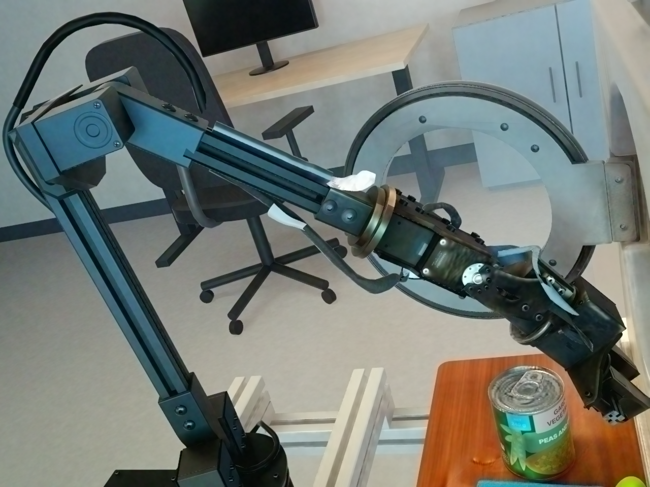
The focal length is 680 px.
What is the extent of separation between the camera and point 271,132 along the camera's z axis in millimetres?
2252

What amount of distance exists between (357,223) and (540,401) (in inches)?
11.19

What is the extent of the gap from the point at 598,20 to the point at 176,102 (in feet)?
6.014

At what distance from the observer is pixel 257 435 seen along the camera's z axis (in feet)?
1.816

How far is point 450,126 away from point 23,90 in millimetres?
360

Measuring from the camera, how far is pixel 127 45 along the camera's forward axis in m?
2.099

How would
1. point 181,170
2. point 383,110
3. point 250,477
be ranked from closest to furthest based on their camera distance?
point 250,477
point 383,110
point 181,170

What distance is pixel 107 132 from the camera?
35.4 centimetres

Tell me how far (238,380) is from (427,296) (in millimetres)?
267

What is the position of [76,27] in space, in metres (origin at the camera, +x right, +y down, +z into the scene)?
(-0.138, -0.120, 0.377)

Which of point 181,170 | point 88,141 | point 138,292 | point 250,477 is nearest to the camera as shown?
point 88,141

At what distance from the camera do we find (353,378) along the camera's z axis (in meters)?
0.766

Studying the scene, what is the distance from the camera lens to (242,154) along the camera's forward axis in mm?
402

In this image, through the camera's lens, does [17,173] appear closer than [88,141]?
No

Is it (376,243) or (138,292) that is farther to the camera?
(138,292)

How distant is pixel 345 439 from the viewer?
694 millimetres

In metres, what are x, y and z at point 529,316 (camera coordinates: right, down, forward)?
(0.135, 0.048, 0.446)

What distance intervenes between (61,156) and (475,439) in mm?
499

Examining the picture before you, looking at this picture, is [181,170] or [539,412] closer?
[539,412]

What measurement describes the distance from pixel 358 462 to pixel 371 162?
0.951 ft

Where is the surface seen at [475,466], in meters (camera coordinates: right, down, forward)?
(0.144, 0.214, 0.650)

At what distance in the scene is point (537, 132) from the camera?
0.575 meters

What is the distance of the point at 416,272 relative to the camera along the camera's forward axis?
43.7cm
